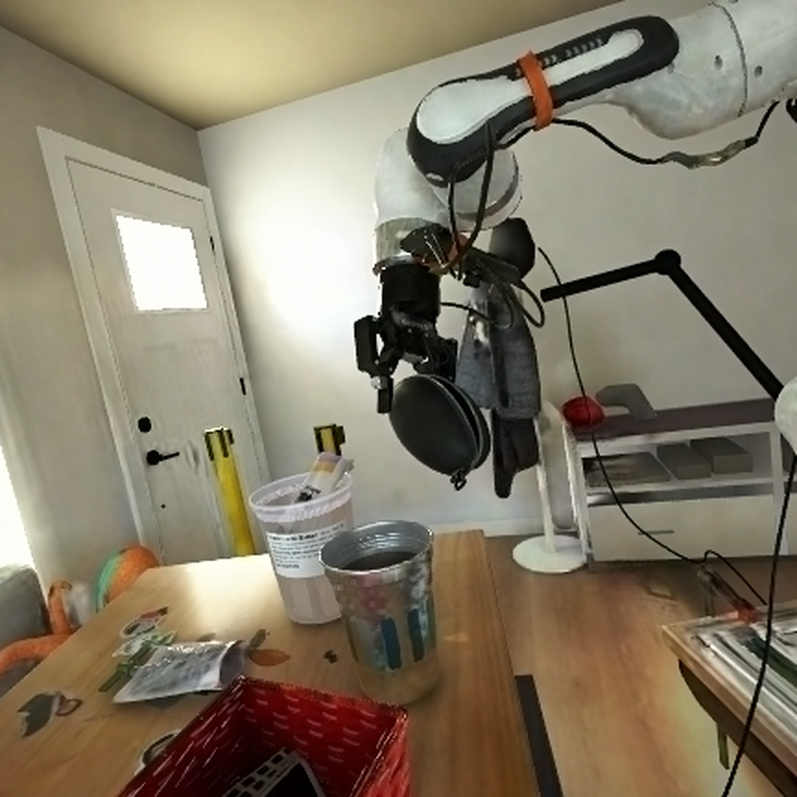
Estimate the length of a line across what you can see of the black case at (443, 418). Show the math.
True size ≈ 8.3 cm
Edges: (413, 457), (464, 392)
Apparent size = sqrt((464 - 413)^2 + (457 - 392)^2) = 83 px
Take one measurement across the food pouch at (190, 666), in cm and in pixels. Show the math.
True size ≈ 11.9 cm
Edges: (127, 675), (245, 659)
Apparent size = sqrt((245 - 127)^2 + (675 - 659)^2) = 119 px
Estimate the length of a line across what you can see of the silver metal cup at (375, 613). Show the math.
True size ≈ 7.6 cm
Edges: (341, 615), (435, 610)
Apparent size = sqrt((435 - 341)^2 + (615 - 610)^2) = 94 px
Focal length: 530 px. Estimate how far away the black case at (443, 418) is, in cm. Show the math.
Depth = focal length * true size / apparent size = 530 * 8.3 / 83 = 53.0 cm
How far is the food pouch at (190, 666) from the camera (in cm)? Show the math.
Depth = focal length * true size / apparent size = 530 * 11.9 / 119 = 53.0 cm
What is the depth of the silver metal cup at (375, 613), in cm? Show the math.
Depth = focal length * true size / apparent size = 530 * 7.6 / 94 = 42.9 cm
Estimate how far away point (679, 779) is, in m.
1.322
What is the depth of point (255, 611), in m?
0.615
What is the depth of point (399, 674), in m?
0.420
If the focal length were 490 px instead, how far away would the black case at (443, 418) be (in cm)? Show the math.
Depth = focal length * true size / apparent size = 490 * 8.3 / 83 = 49.0 cm
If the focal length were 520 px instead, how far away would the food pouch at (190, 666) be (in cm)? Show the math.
Depth = focal length * true size / apparent size = 520 * 11.9 / 119 = 52.0 cm
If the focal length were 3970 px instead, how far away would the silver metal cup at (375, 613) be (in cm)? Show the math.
Depth = focal length * true size / apparent size = 3970 * 7.6 / 94 = 321.0 cm
